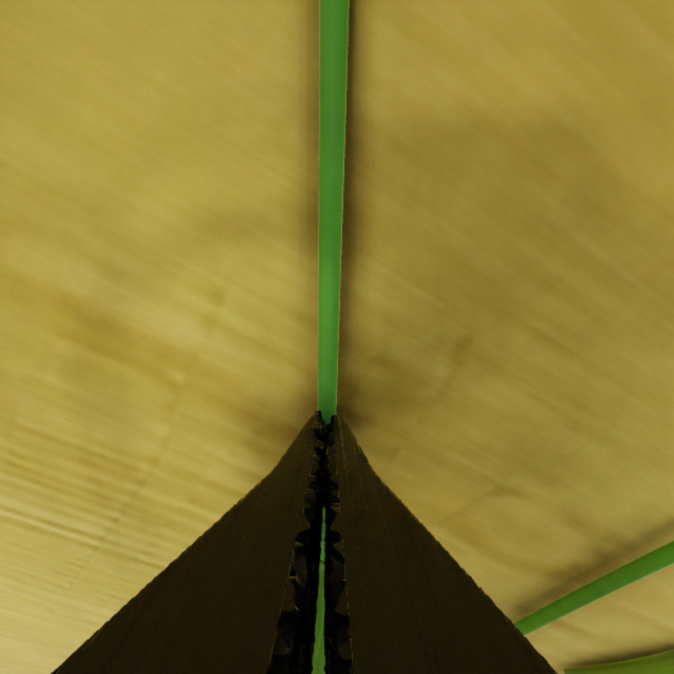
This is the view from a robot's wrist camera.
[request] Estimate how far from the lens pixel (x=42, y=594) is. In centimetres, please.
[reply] 15.0 centimetres from the camera.
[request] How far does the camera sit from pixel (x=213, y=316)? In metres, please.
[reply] Pixel (x=213, y=316) sits about 0.085 metres away.
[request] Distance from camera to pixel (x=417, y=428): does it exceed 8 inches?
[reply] No
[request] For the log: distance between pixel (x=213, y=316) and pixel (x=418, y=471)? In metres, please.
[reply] Roughly 0.080 metres.
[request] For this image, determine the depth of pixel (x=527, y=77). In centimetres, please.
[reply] 6.1 centimetres or so.
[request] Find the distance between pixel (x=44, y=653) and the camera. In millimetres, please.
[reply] Around 177 millimetres.
